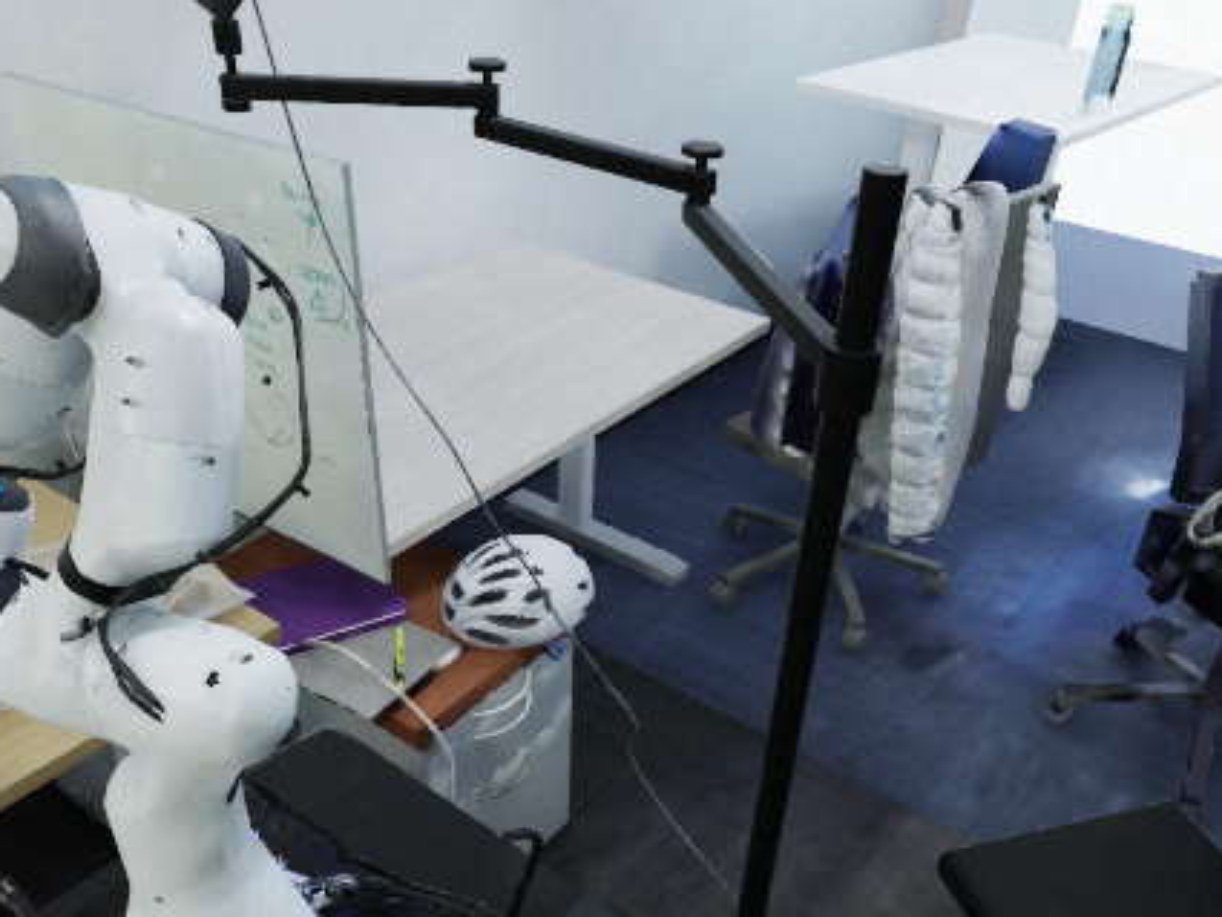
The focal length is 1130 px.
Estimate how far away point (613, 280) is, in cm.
264.1
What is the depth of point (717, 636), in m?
2.774
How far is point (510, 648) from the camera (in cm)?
180.8
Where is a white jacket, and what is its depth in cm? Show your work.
Pixel: (910, 403)
Endpoints: (894, 542), (963, 184)
Apparent span = sqrt((963 - 894)**2 + (542 - 184)**2) = 365 px
Real span ~ 71.2 cm
Distance = focal length * real span / apparent span = 1130 * 71.2 / 365 = 220.4 cm
